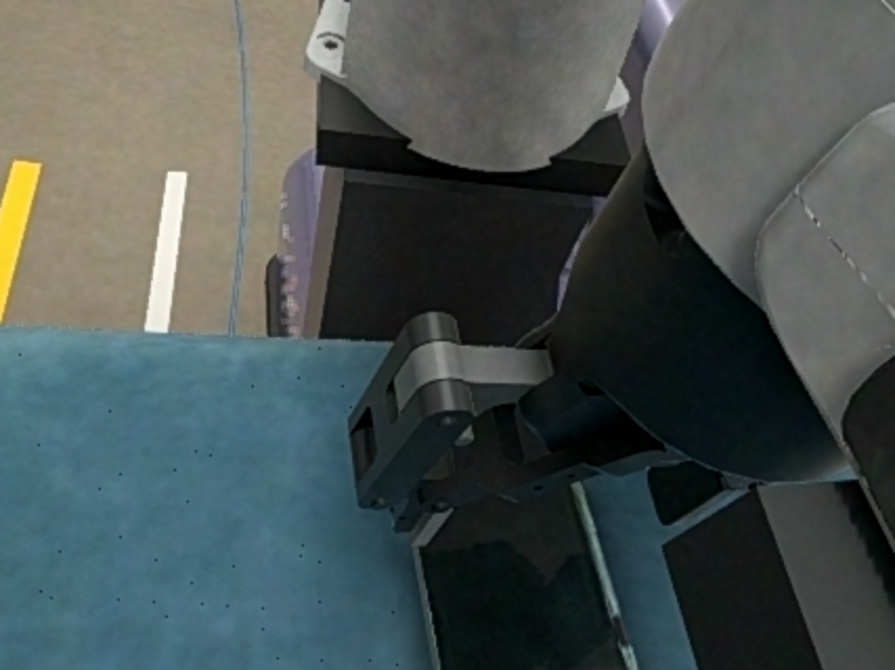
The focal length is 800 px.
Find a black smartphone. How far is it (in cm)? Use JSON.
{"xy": [552, 608], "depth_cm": 29.6}
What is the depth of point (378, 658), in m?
0.284
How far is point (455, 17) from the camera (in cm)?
36.5
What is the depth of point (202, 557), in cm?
29.2
